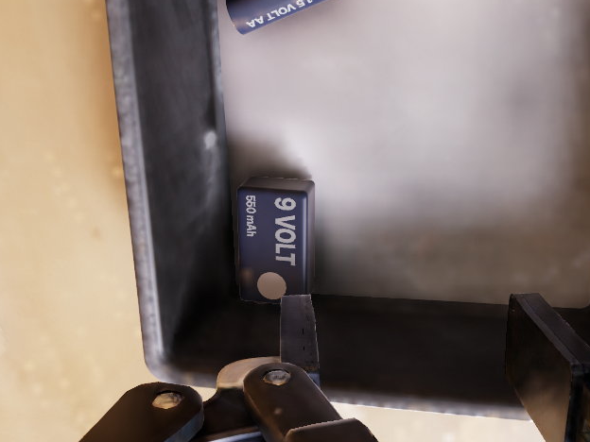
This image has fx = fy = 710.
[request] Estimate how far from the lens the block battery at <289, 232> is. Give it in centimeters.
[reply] 25.4 cm
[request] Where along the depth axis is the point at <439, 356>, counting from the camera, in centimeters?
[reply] 24.5 cm
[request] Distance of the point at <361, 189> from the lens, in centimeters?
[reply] 26.1 cm
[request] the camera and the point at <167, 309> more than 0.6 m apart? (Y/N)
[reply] N
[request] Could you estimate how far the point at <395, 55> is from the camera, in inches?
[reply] 9.5 in
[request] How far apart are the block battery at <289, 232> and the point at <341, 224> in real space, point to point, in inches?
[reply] 0.9 in
